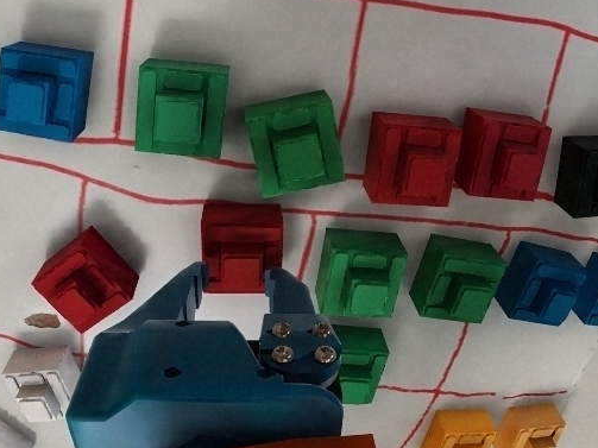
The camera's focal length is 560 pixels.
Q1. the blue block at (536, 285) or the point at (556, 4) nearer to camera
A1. The point at (556, 4).

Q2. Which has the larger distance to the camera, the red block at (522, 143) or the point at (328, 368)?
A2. The red block at (522, 143).

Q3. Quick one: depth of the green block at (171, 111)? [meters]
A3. 0.180 m.

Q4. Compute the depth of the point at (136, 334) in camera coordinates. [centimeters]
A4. 13.9 cm.

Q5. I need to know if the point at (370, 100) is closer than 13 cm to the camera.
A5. No.

